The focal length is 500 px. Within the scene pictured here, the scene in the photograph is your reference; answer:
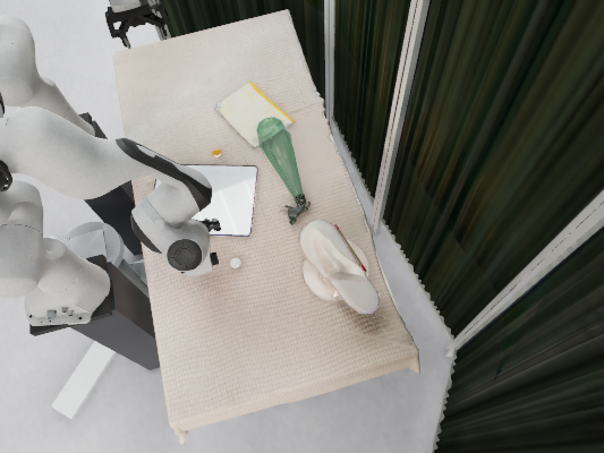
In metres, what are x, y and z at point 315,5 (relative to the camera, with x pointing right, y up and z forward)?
(0.048, 0.786, 1.787)

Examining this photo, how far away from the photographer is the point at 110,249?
1.624 m

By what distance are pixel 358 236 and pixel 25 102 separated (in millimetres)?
900

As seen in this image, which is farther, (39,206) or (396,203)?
(396,203)

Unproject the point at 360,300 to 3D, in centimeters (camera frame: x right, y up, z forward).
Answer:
(14.2, -17.9, 122.0)

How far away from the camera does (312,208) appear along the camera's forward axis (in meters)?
1.408

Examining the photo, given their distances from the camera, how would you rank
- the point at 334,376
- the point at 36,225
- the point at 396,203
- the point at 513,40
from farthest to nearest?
the point at 396,203, the point at 334,376, the point at 36,225, the point at 513,40

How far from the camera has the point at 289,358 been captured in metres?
1.233

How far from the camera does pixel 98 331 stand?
1.417 m

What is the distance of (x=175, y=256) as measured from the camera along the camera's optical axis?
0.992 metres

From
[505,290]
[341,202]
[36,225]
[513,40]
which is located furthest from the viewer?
[341,202]

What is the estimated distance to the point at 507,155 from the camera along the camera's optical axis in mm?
1071

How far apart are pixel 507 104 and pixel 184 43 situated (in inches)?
44.65

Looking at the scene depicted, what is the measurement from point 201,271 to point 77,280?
0.301 metres

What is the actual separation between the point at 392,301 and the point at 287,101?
708 mm

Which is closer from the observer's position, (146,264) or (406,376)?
(146,264)

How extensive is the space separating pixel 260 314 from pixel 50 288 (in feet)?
1.633

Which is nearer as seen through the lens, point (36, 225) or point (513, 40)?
point (513, 40)

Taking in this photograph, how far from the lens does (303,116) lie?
154.7 centimetres

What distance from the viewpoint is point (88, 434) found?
1.854 meters

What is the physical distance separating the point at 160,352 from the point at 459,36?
1005 mm

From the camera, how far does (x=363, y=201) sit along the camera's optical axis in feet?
7.297

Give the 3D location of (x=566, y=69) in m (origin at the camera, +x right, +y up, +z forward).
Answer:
(0.423, 0.251, 0.816)
